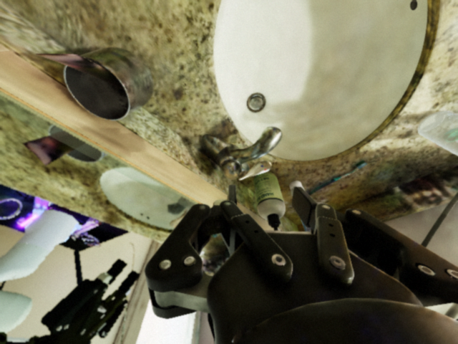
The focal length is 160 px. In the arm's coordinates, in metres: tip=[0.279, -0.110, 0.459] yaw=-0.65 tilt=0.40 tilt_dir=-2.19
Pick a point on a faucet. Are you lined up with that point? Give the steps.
Faucet: pixel (264, 145)
Spot straight below the gripper: (244, 90)
Error right in the picture ≈ 0.029 m
Error up in the picture ≈ -0.033 m
Picture right, in the arm's axes = (cos(yaw), sin(yaw)) = (cos(-0.65), sin(-0.65)) = (0.796, -0.605)
Picture up, in the arm's axes = (-sin(yaw), cos(yaw)) = (0.605, 0.796)
Move = error right * picture right + error up * picture up = 0.029 * (0.796, -0.605) + (-0.033) * (0.605, 0.796) = (0.003, -0.044) m
Goal = tip + move = (0.279, -0.110) + (0.003, -0.044) = (0.282, -0.154) m
Length of the move = sqrt(0.003^2 + (-0.044)^2) = 0.044 m
Lined up (within 0.02 m)? 0.044 >= 0.02, so no
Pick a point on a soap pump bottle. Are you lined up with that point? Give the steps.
Soap pump bottle: pixel (265, 181)
Spot straight below the gripper: (244, 90)
Error right in the picture ≈ 0.059 m
Error up in the picture ≈ -0.166 m
Picture right, in the arm's axes = (cos(yaw), sin(yaw)) = (cos(-0.65), sin(-0.65)) = (0.796, -0.605)
Picture up, in the arm's axes = (-sin(yaw), cos(yaw)) = (0.605, 0.796)
Move = error right * picture right + error up * picture up = 0.059 * (0.796, -0.605) + (-0.166) * (0.605, 0.796) = (-0.053, -0.168) m
Goal = tip + move = (0.279, -0.110) + (-0.053, -0.168) = (0.226, -0.278) m
Length of the move = sqrt((-0.053)^2 + (-0.168)^2) = 0.176 m
Lined up (within 0.02 m)? 0.176 >= 0.02, so no
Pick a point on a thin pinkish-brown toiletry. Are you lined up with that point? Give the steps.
Thin pinkish-brown toiletry: pixel (81, 67)
Spot straight below the gripper: (244, 90)
Error right in the picture ≈ -0.214 m
Error up in the picture ≈ 0.093 m
Picture right, in the arm's axes = (cos(yaw), sin(yaw)) = (cos(-0.65), sin(-0.65)) = (0.796, -0.605)
Picture up, in the arm's axes = (-sin(yaw), cos(yaw)) = (0.605, 0.796)
Move = error right * picture right + error up * picture up = -0.214 * (0.796, -0.605) + 0.093 * (0.605, 0.796) = (-0.114, 0.203) m
Goal = tip + move = (0.279, -0.110) + (-0.114, 0.203) = (0.165, 0.093) m
Length of the move = sqrt((-0.114)^2 + 0.203^2) = 0.233 m
Lined up (within 0.02 m)? 0.233 >= 0.02, so no
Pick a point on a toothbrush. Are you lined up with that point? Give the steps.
Toothbrush: pixel (361, 165)
Spot straight below the gripper: (244, 90)
Error right in the picture ≈ 0.310 m
Error up in the picture ≈ -0.134 m
Picture right, in the arm's axes = (cos(yaw), sin(yaw)) = (cos(-0.65), sin(-0.65)) = (0.796, -0.605)
Picture up, in the arm's axes = (-sin(yaw), cos(yaw)) = (0.605, 0.796)
Move = error right * picture right + error up * picture up = 0.310 * (0.796, -0.605) + (-0.134) * (0.605, 0.796) = (0.166, -0.294) m
Goal = tip + move = (0.279, -0.110) + (0.166, -0.294) = (0.445, -0.404) m
Length of the move = sqrt(0.166^2 + (-0.294)^2) = 0.338 m
Lined up (within 0.02 m)? 0.338 >= 0.02, so no
